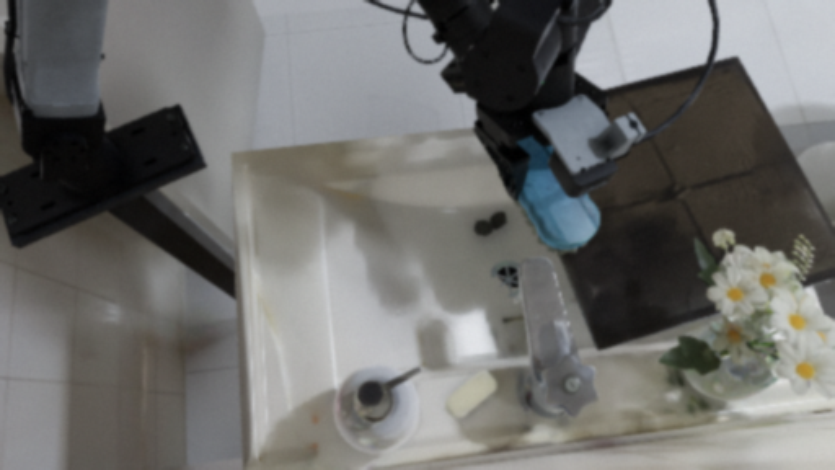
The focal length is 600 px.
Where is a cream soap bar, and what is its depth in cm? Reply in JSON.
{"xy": [455, 400], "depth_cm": 56.4}
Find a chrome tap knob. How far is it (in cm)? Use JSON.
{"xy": [574, 392], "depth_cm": 48.6}
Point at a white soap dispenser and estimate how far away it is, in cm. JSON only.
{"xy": [385, 407], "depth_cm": 45.3}
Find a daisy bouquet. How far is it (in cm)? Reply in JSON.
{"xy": [767, 289], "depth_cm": 45.5}
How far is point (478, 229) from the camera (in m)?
0.714
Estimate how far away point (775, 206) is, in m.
0.632
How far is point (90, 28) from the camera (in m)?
0.436
